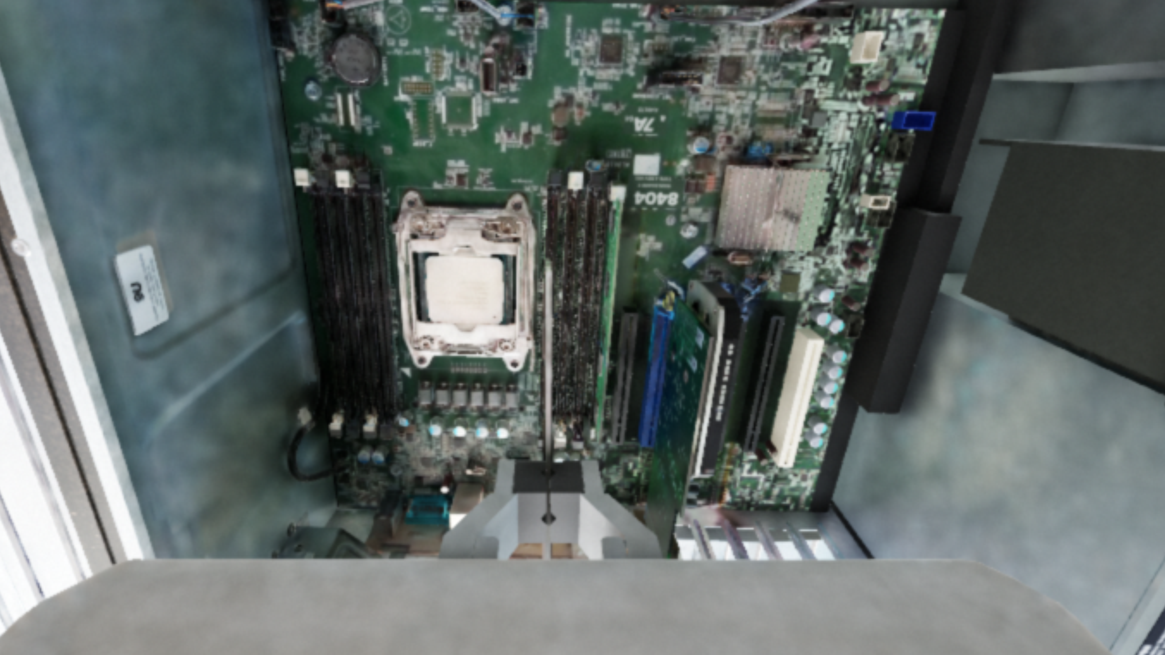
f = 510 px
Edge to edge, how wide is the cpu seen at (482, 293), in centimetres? 4.4 centimeters
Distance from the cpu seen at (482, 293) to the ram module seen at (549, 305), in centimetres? 14.9 centimeters
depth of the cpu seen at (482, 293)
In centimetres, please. 28.3 centimeters
